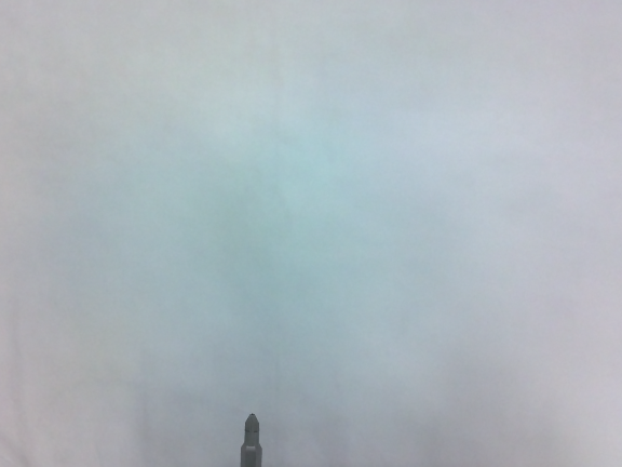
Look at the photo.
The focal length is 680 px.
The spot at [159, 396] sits 21.5 centimeters from the camera.
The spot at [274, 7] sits 16.3 centimeters from the camera.
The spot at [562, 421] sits 17.2 centimeters from the camera.
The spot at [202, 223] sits 18.9 centimeters from the camera.
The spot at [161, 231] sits 19.5 centimeters from the camera.
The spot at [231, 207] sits 18.4 centimeters from the camera.
